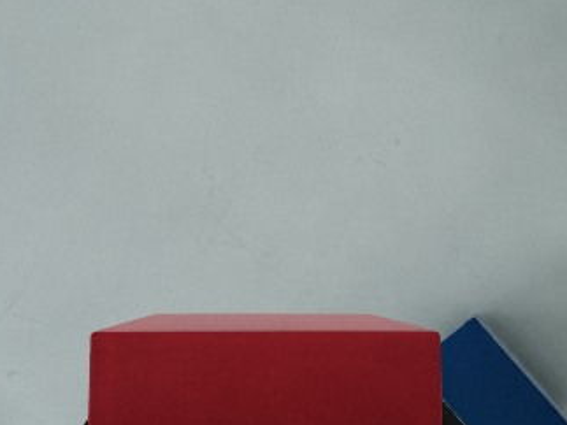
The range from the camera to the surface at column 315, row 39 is 29.8 cm.
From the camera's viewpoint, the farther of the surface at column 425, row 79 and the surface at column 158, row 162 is the surface at column 158, row 162.
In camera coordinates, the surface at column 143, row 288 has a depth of 31.3 cm.
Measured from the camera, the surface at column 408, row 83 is 27.8 cm away.
